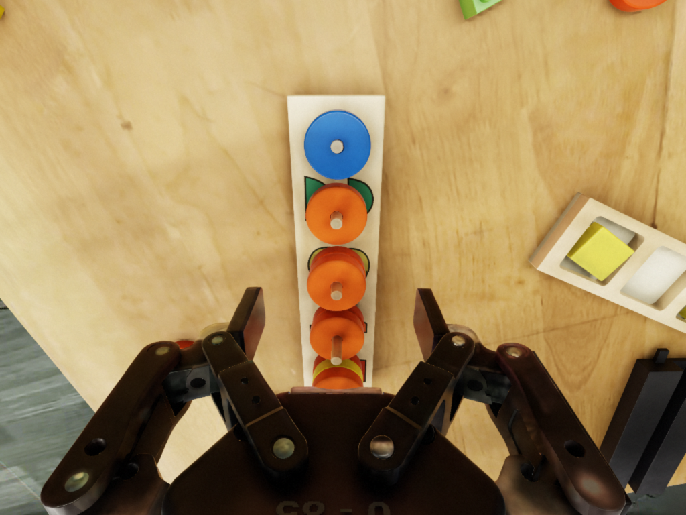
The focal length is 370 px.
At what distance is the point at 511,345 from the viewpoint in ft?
0.45

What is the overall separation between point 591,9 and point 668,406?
0.31 metres

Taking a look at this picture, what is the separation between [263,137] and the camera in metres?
0.22

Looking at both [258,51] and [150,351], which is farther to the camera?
[258,51]

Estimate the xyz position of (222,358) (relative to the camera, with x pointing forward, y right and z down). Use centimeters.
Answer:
(12.9, -4.2, 3.5)

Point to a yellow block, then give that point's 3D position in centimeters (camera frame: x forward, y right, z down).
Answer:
[605,248], at (23.8, 16.8, -0.6)

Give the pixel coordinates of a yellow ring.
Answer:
[346, 363]

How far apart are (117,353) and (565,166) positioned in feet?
1.14

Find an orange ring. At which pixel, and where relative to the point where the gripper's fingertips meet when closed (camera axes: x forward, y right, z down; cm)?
(323, 197), offset (2.2, -0.9, -5.3)

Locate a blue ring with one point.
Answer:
[350,137]

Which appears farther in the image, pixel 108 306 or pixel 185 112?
pixel 108 306

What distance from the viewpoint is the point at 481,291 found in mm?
268

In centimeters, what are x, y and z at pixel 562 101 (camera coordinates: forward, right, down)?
(21.3, 12.6, -8.9)

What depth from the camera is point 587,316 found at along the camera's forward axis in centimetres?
27.9

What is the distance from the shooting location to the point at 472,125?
21.9 centimetres

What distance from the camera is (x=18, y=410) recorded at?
1.51 meters

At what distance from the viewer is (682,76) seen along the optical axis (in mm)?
208

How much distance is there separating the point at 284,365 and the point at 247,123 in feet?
0.60

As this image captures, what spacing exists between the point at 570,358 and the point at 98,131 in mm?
368

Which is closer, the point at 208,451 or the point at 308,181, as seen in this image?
the point at 208,451

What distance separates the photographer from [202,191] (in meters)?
0.23
